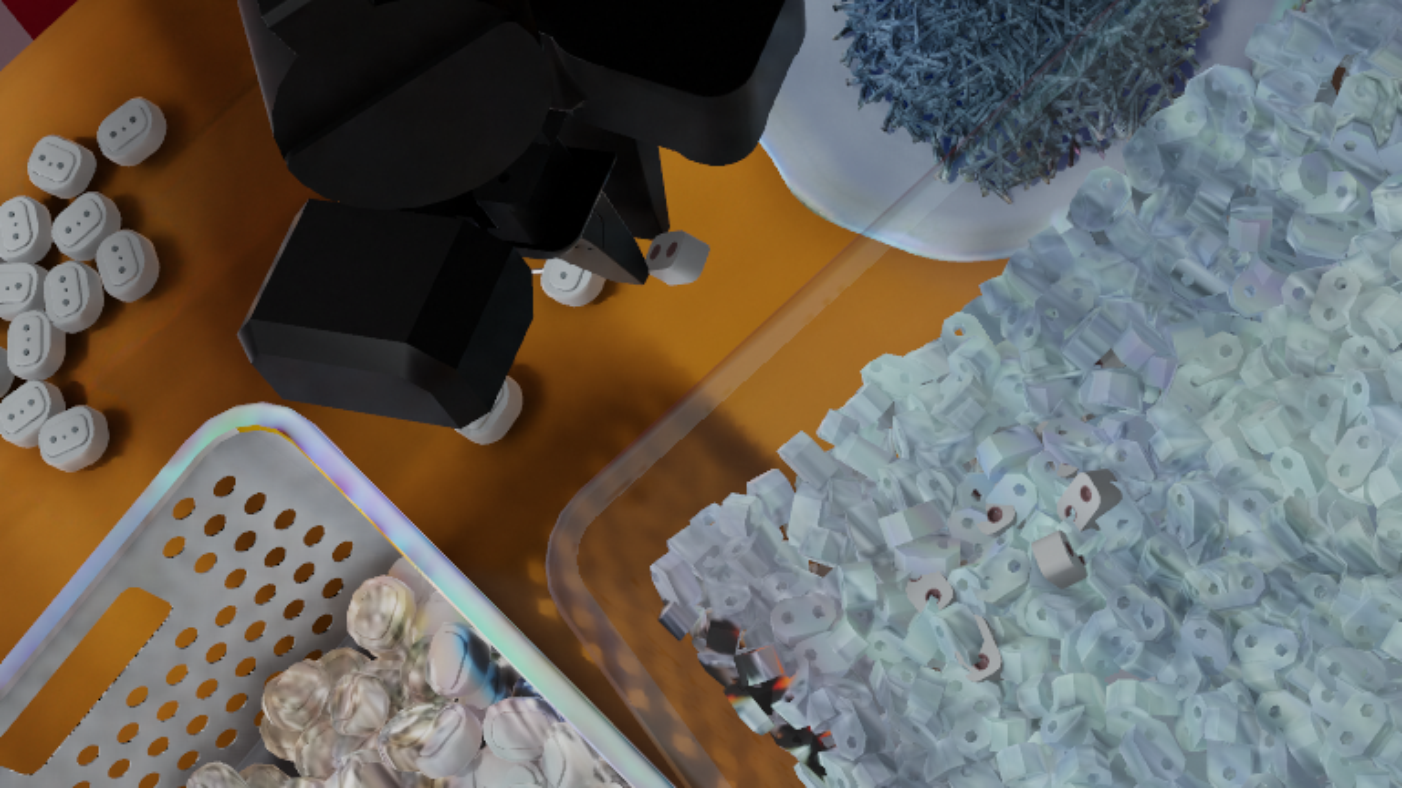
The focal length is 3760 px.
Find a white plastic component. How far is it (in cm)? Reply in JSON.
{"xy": [79, 283], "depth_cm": 122.1}
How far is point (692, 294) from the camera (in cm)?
113.5
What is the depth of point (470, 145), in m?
0.76
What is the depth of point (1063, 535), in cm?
95.8
